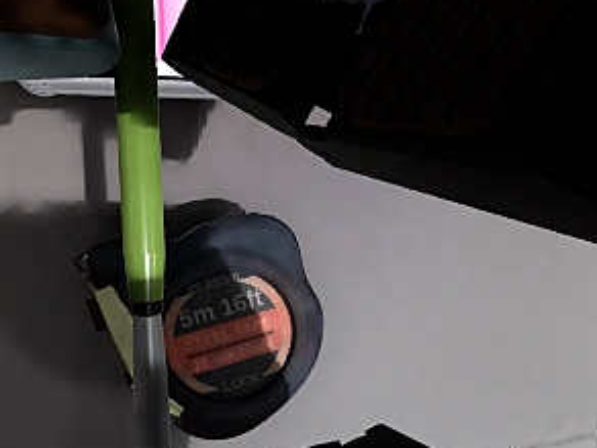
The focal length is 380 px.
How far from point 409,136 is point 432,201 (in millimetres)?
137

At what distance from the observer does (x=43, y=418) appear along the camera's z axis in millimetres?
114

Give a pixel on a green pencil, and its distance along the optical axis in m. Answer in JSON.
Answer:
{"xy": [142, 254], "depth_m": 0.059}

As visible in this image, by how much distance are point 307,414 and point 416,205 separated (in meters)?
0.094

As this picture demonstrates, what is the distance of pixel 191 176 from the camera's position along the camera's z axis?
13.8 centimetres

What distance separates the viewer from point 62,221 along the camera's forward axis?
0.120 meters

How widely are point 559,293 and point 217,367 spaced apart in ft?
0.506

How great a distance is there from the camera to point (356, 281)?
0.161 m

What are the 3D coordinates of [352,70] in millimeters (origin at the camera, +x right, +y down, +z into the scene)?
(4, -17, 51)

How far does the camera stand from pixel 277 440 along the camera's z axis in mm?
147

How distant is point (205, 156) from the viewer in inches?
5.54

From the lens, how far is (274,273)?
11.0cm

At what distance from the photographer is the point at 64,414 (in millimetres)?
117

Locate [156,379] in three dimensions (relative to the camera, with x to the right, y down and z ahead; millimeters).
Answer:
(-26, 28, 60)
